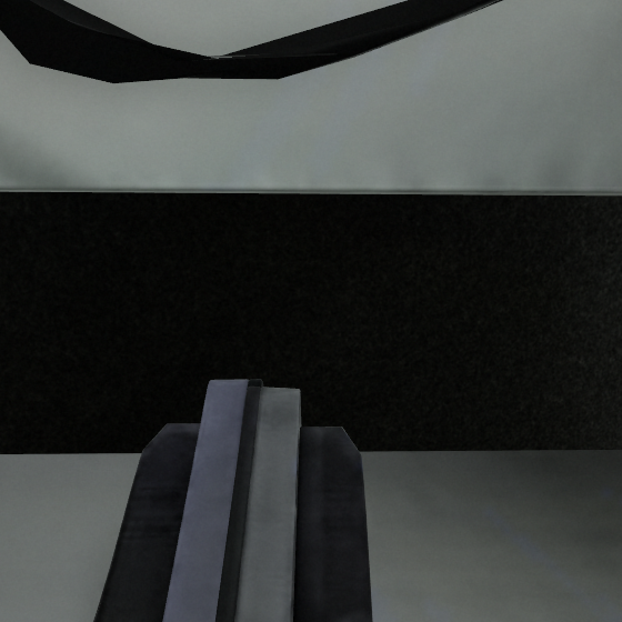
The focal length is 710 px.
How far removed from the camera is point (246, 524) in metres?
0.067

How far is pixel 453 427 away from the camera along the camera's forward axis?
104.1 cm

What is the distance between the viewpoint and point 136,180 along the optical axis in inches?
6.24

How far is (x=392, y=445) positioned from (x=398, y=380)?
9.8 centimetres

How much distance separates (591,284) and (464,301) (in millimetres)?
203

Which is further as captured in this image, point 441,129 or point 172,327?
point 172,327

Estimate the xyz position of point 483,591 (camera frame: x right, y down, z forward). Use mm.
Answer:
(42, 69, 173)

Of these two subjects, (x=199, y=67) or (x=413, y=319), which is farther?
(x=413, y=319)

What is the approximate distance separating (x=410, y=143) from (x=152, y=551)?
12.7 centimetres

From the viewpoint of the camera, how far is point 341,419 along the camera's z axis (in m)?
0.998

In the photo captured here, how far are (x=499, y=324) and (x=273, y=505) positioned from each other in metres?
0.997

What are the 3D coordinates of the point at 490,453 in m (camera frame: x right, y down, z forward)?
(0.069, 0.055, 0.270)

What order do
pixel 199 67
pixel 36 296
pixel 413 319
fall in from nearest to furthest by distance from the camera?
pixel 199 67, pixel 36 296, pixel 413 319

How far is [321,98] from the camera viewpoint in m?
0.165

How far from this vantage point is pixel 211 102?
0.523 feet

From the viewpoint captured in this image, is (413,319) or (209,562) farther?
(413,319)

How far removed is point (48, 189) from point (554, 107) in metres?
0.124

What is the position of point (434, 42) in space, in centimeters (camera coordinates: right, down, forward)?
(2.9, -6.4, 16.9)

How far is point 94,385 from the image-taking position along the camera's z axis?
0.914 meters

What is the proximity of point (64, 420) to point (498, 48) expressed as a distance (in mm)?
848

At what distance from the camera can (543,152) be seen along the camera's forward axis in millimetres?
181

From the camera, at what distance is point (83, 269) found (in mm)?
885

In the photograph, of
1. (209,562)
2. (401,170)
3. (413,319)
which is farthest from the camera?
(413,319)
